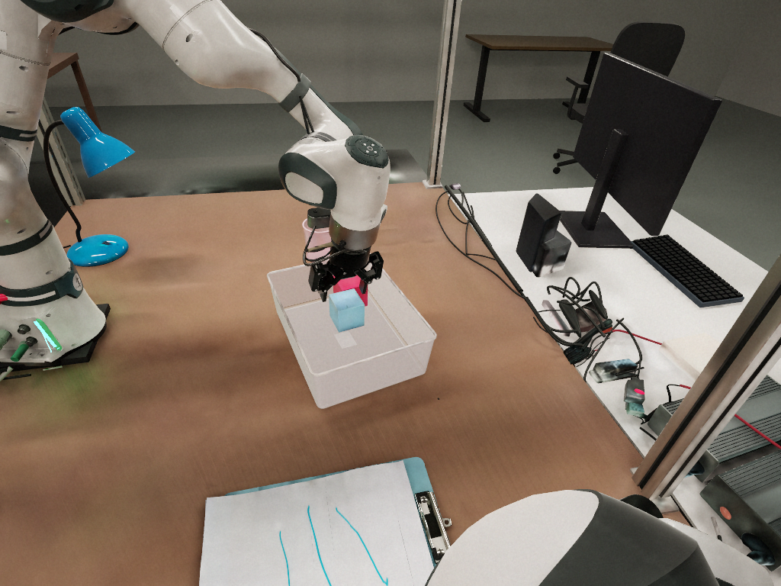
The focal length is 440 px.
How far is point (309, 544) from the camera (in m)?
0.608
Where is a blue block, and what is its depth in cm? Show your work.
Location: (344, 313)
Edge pixels: (342, 291), (351, 328)
Span in pixels = √((351 - 342)² + (328 - 291)²) = 38 px
Physical span ≈ 8.3 cm
Distance = focal length · physical span / span in pixels = 440 · 8.3 / 38 = 96.1 cm
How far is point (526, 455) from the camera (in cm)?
74.1
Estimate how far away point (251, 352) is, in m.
0.901
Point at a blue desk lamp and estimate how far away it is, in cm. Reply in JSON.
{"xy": [94, 156], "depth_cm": 92.1}
